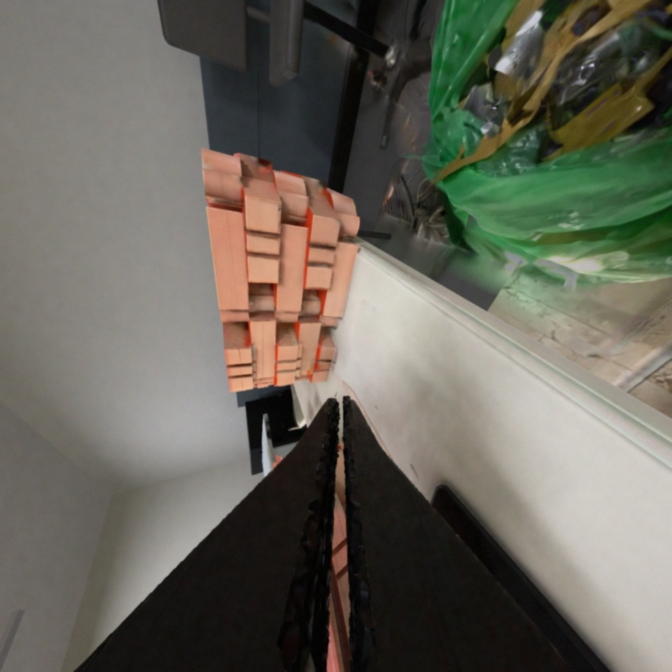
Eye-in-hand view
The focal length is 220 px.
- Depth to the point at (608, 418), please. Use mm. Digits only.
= 131
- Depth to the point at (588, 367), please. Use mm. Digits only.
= 640
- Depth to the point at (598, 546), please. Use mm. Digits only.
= 135
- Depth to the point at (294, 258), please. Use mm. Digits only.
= 336
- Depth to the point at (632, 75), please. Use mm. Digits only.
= 361
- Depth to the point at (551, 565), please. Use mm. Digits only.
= 157
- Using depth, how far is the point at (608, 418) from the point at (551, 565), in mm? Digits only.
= 116
